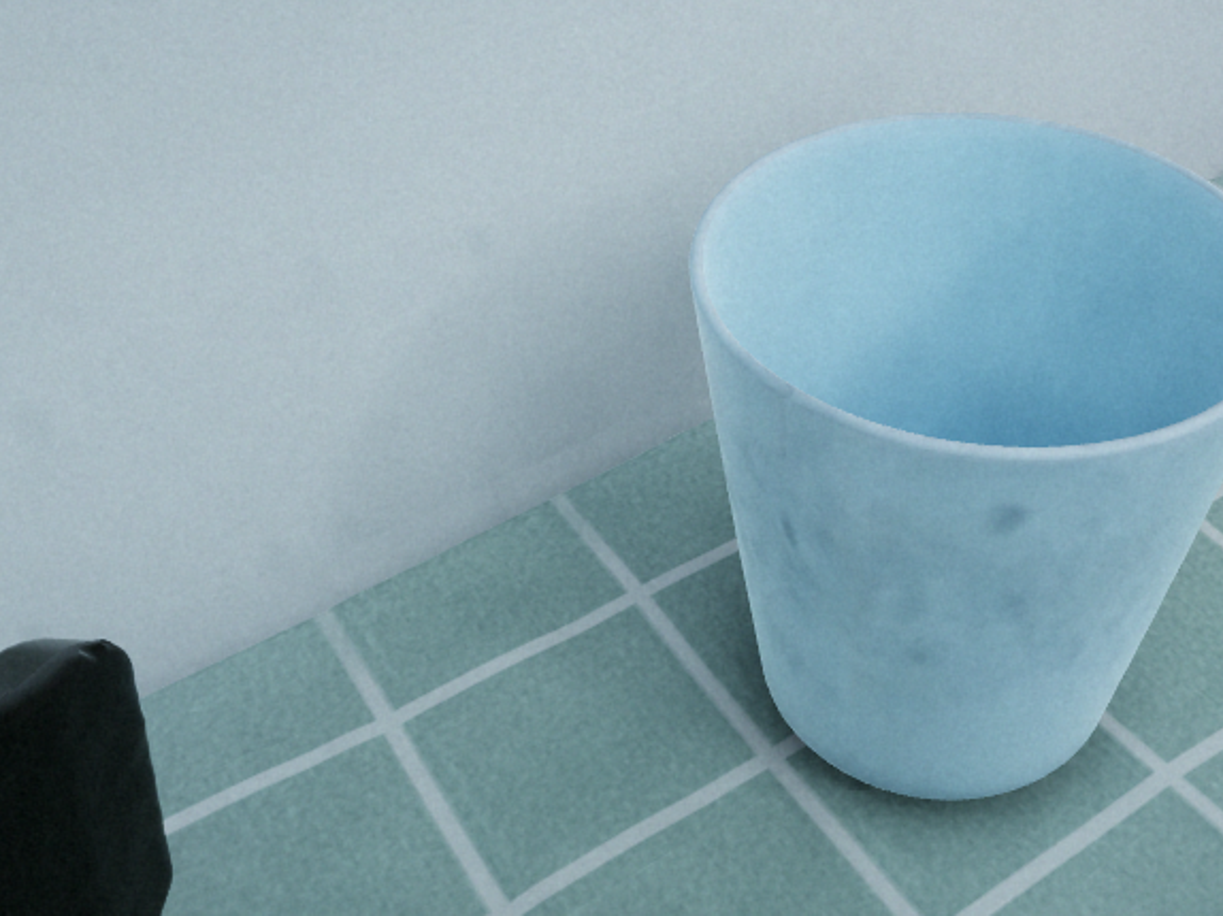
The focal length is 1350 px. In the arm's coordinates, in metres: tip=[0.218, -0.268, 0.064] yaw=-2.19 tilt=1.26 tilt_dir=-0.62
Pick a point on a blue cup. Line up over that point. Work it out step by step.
Blue cup: at (1045, 461)
Spot straight below the gripper: below the image
Gap right in the image ≈ 0.022 m
Gap up in the image ≈ 0.050 m
Image right, in the arm's axes = (cos(yaw), sin(yaw)) = (cos(-2.19), sin(-2.19)) = (-0.580, -0.814)
Image up, in the arm's axes = (-sin(yaw), cos(yaw)) = (0.814, -0.580)
Move = gap right × image right + gap up × image up = 0.022 × (-0.580, -0.814) + 0.050 × (0.814, -0.580) = (0.028, -0.047) m
Target = tip + move = (0.218, -0.268) + (0.028, -0.047) = (0.246, -0.315) m
Length of the move = √(0.028² + (-0.047)²) = 0.055 m
Already lined up (within 0.02 m)? 0.055 ≥ 0.02, so no
